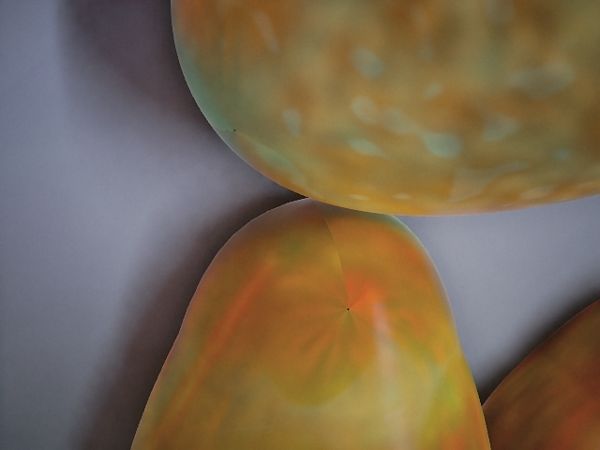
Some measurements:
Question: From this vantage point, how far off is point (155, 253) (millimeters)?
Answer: 81mm

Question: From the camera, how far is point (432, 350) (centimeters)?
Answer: 7.0cm

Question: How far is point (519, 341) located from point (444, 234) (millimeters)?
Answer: 29mm

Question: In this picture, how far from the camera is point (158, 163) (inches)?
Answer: 3.0in

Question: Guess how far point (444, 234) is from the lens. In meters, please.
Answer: 0.091m

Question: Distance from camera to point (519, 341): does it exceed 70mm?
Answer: yep

